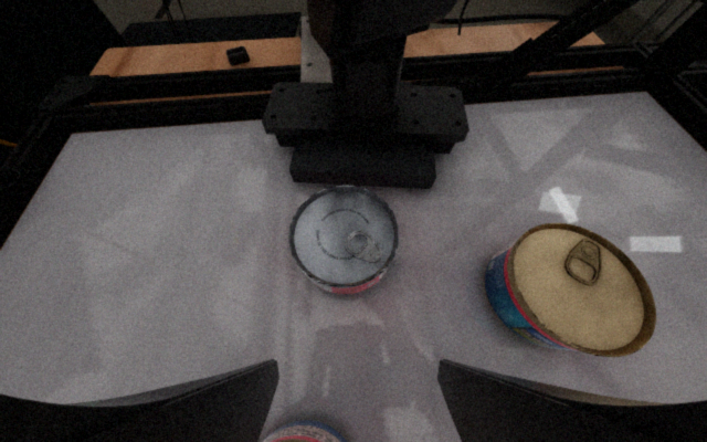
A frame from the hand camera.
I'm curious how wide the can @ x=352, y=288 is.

about 85mm

